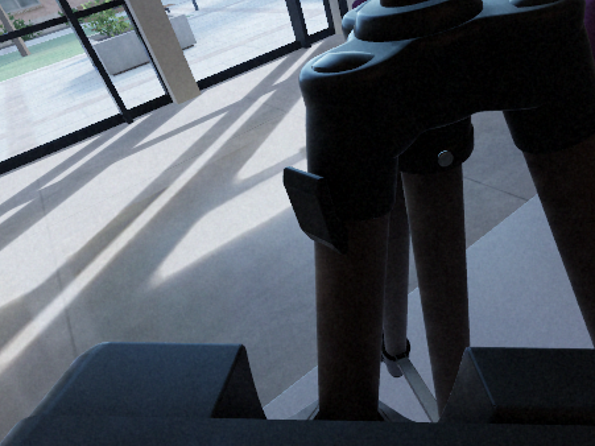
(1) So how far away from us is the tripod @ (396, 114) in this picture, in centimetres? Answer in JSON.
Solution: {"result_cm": 8.2}
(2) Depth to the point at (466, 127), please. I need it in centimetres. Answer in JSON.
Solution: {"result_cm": 10.1}
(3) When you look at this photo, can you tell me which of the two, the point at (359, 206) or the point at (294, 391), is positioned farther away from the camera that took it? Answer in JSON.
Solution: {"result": "point at (294, 391)"}
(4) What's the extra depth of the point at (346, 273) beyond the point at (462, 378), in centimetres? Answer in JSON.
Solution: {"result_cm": 4.9}
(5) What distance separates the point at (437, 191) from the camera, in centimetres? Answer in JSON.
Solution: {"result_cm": 11.2}
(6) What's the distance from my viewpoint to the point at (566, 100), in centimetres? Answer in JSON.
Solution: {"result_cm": 8.5}
